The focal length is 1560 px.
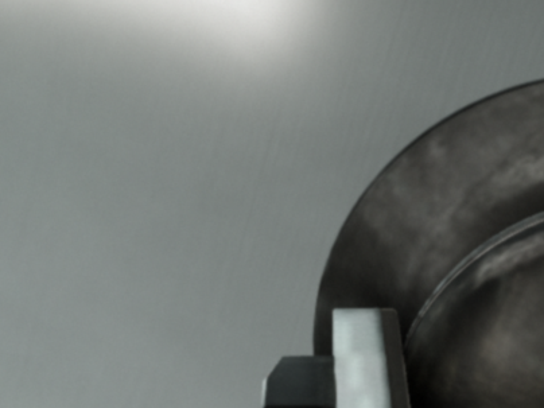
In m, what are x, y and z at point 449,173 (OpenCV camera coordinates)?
(0.018, -0.003, 0.163)

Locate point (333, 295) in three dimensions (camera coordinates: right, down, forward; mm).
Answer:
(7, 10, 170)

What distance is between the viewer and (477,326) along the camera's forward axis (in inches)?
5.73

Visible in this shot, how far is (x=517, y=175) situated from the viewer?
161mm

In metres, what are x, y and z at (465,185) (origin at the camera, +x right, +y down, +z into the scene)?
(0.020, -0.002, 0.162)

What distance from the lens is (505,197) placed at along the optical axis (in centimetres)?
16.1

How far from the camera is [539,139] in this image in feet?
0.528

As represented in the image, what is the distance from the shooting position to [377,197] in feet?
0.544

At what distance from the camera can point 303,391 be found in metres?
0.150

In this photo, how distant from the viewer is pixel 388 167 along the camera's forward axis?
0.165 metres

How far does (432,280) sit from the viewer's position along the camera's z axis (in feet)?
0.535

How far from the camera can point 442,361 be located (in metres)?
0.147
